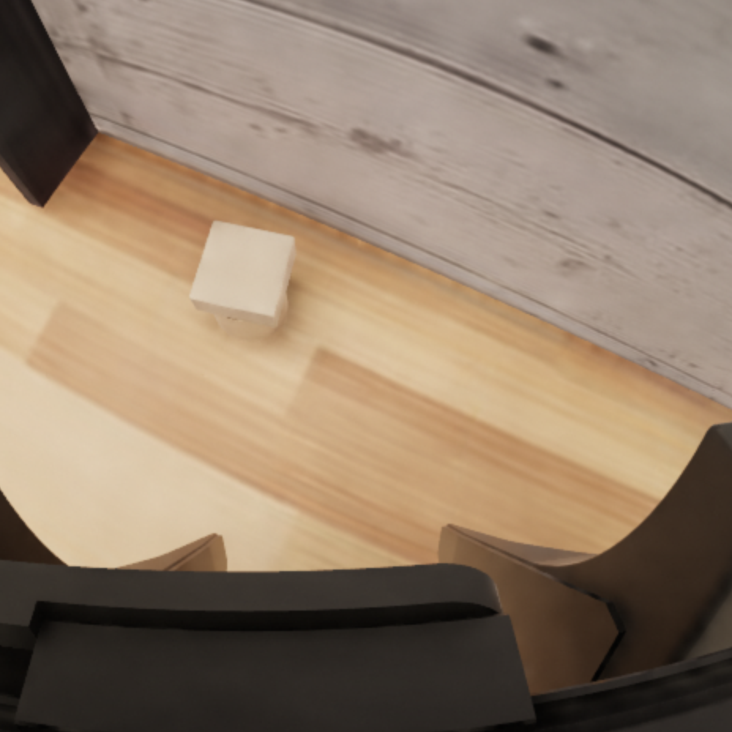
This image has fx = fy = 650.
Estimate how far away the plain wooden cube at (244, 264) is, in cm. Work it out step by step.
Actual span ≈ 3.0 cm
Endpoints: (231, 318), (254, 228)
Span in pixels = √((254 - 231)² + (318 - 228)²) = 93 px
Distance = focal length · actual span / span in pixels = 650 · 3.0 / 93 = 21.0 cm
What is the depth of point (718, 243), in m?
0.150
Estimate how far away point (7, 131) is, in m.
0.216
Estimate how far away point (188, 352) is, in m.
0.244
